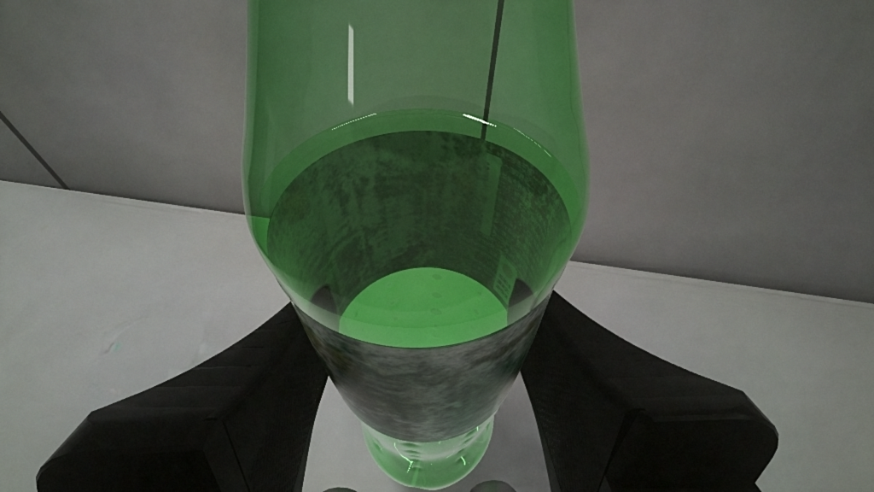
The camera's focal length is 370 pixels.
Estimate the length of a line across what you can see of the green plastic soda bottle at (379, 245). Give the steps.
Real size ≈ 4.7 cm
Edges: (255, 245), (577, 245)
Size in pixels = 577 − 255 = 322 px
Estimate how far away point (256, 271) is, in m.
0.289
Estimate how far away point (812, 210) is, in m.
0.238
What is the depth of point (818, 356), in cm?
24.5
